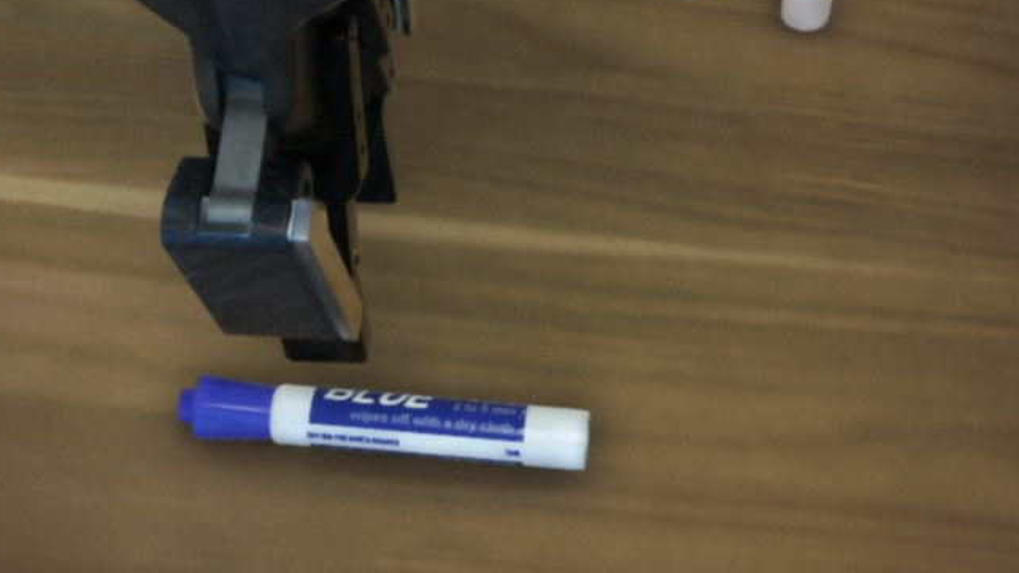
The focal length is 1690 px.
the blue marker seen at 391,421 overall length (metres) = 0.09
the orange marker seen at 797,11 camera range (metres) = 0.60
